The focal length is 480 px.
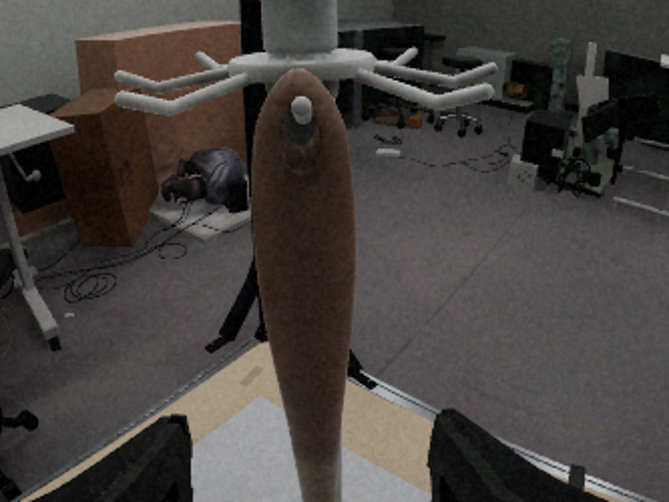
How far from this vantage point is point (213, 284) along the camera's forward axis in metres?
1.924

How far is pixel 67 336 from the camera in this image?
5.193ft

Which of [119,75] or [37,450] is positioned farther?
[37,450]

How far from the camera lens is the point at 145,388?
141.1cm

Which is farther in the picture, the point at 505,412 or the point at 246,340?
the point at 246,340

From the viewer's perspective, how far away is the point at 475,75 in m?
0.130

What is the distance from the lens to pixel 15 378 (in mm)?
1367

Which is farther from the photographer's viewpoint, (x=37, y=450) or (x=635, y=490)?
(x=37, y=450)

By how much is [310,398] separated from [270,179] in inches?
2.60

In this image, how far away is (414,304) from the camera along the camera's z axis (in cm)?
183.7

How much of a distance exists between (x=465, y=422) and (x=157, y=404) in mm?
1429

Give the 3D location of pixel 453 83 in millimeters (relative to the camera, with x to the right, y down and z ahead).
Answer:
(35, -48, 131)

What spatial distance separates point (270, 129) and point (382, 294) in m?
1.823

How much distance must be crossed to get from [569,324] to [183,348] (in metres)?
1.426

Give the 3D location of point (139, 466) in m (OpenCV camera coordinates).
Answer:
(-0.030, 0.034, 0.066)

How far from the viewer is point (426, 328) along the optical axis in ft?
5.620

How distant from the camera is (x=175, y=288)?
6.194 ft
